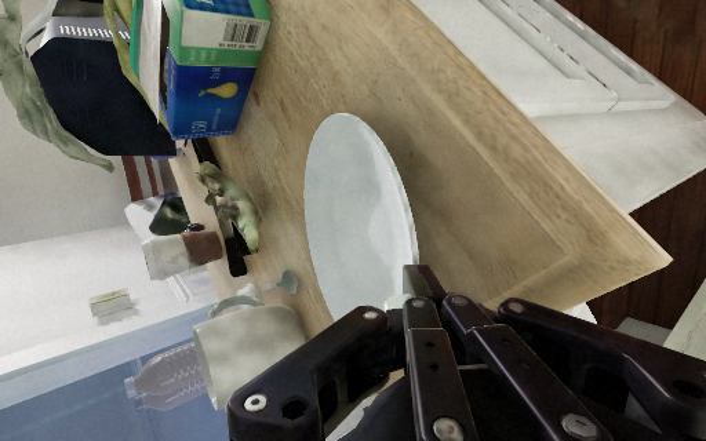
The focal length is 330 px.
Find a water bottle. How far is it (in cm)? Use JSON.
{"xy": [167, 368], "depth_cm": 52.0}
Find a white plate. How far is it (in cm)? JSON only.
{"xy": [352, 255], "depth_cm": 26.2}
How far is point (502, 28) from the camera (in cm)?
34.6
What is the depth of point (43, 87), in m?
0.535
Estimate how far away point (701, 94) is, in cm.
71.0
